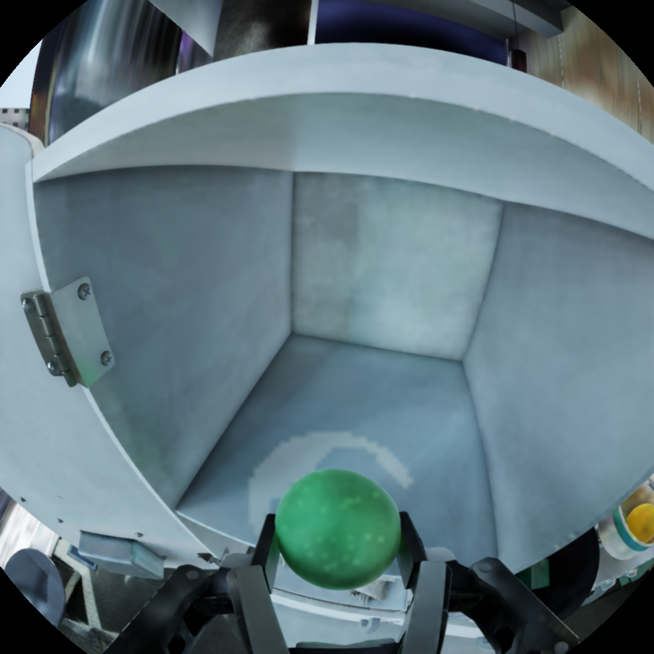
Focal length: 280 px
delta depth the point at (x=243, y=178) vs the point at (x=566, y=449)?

roughly 84 mm

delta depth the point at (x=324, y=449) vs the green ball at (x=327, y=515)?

roughly 128 mm

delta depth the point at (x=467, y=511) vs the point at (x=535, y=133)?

roughly 137 mm

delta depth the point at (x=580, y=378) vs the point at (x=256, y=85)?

roughly 79 mm

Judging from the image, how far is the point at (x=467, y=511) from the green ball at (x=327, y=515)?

roughly 147 mm

